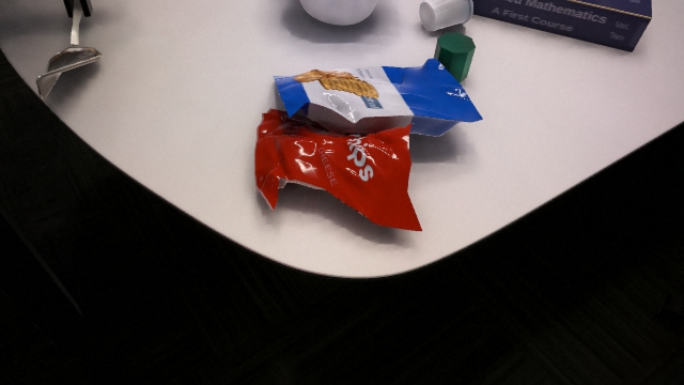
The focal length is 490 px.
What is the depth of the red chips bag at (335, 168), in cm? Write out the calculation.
Actual size ≈ 13.0 cm
Opposite edges: (254, 160), (409, 176)
Size in pixels = √((409 − 254)² + (176 − 160)²) = 156 px
Distance from the camera = focal length × actual size / size in pixels = 490 × 13.0 / 156 = 40.8 cm
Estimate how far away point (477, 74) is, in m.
0.543
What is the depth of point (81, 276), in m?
1.227
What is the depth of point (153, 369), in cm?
108.8
